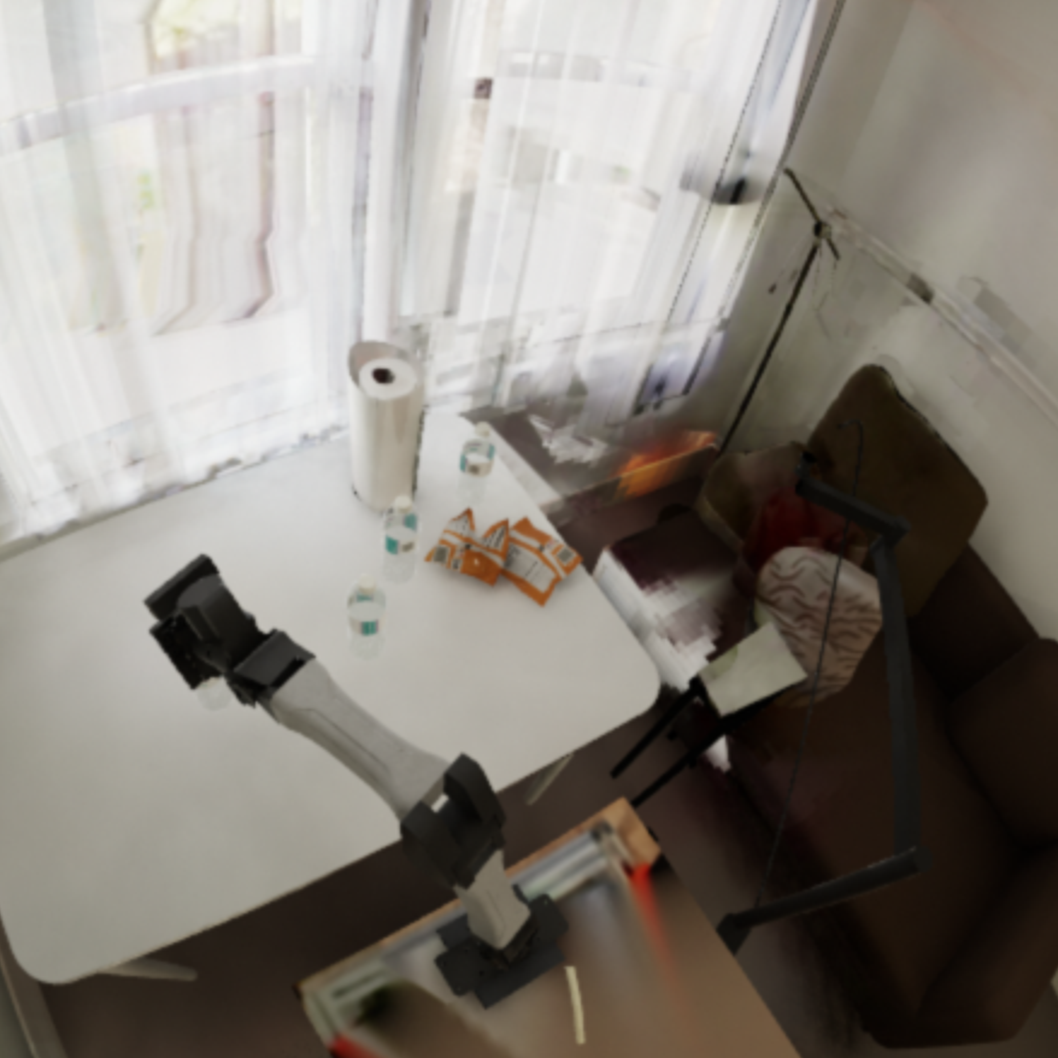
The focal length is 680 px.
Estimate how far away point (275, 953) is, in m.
1.529
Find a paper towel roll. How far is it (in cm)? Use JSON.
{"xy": [384, 437], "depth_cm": 111.8}
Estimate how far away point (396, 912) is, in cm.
162.7
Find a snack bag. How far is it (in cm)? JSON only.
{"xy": [531, 567], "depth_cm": 122.9}
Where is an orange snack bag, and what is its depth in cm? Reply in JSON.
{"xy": [463, 543], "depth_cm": 119.5}
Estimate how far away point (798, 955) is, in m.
1.638
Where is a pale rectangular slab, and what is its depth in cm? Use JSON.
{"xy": [770, 656], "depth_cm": 142.4}
